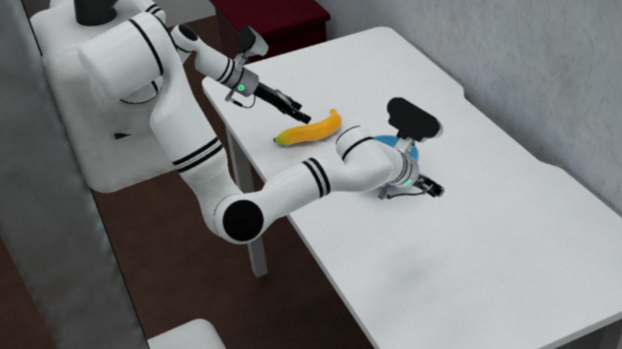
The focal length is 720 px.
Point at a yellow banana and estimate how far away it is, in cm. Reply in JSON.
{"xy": [311, 133], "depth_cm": 172.9}
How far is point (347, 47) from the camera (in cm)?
208.7
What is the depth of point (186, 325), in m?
1.949
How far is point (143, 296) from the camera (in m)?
2.451
